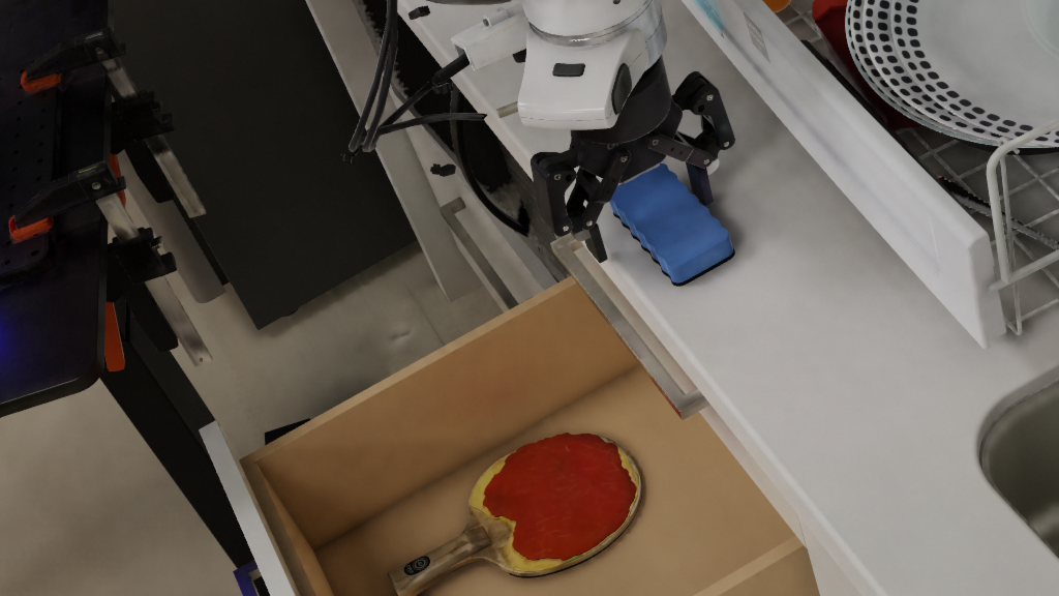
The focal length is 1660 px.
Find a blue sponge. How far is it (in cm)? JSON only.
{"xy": [683, 236], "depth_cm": 120.8}
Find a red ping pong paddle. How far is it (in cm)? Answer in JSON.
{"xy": [587, 505], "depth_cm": 156.0}
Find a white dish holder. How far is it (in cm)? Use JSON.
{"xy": [809, 100], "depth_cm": 114.2}
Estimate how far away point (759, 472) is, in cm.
127.1
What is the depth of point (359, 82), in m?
2.22
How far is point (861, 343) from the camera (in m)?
1.12
